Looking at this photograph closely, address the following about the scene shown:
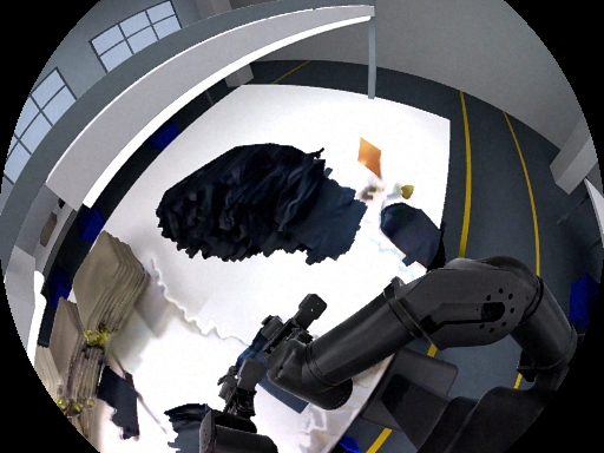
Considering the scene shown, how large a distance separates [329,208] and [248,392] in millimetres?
644

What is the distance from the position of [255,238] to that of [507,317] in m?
0.743

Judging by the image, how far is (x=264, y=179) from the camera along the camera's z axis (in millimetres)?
854

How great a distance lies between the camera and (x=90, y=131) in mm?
125

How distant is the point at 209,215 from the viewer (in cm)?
80.1

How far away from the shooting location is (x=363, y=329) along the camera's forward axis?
0.207m

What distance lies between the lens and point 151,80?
16.3 centimetres

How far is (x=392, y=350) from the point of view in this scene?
7.57 inches

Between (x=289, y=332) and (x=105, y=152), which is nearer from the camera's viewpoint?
(x=105, y=152)

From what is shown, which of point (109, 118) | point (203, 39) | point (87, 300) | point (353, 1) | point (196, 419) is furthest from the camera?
point (87, 300)

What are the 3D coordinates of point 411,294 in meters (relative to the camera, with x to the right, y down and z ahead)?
(0.092, 0.057, 0.153)

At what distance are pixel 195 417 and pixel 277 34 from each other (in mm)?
1092

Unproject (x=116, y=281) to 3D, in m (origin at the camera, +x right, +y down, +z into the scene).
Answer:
(-0.774, 0.228, 0.606)

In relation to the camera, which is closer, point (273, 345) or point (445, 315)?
point (445, 315)

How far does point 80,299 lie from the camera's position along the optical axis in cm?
53.5

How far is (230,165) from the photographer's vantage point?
94.5 cm

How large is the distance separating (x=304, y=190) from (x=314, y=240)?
20.7 centimetres
